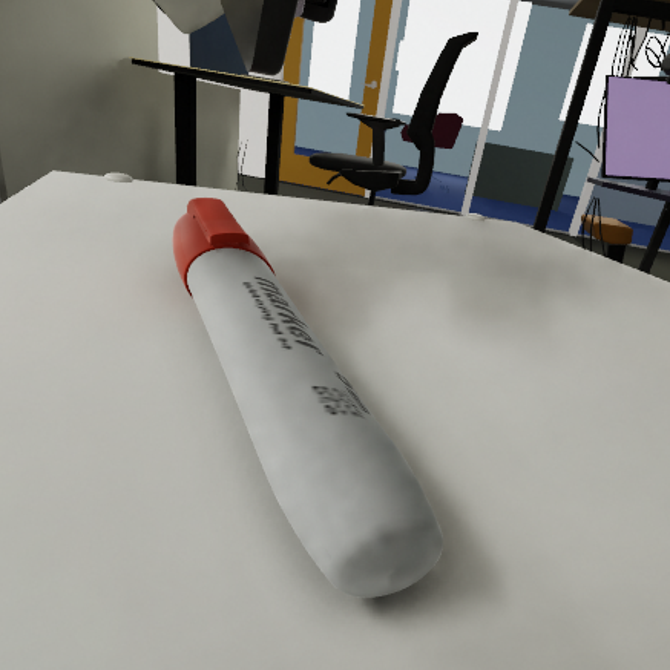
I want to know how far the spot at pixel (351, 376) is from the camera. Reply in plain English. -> The depth is 10.5 cm.
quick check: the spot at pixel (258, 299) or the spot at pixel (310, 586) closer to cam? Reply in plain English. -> The spot at pixel (310, 586) is closer to the camera.
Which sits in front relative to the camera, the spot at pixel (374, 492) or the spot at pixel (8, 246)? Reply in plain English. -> Looks like the spot at pixel (374, 492).
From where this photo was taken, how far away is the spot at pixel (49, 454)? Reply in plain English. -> Close to 7.2 cm.
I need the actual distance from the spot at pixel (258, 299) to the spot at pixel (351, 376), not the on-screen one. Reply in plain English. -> Estimated: 2.6 cm.
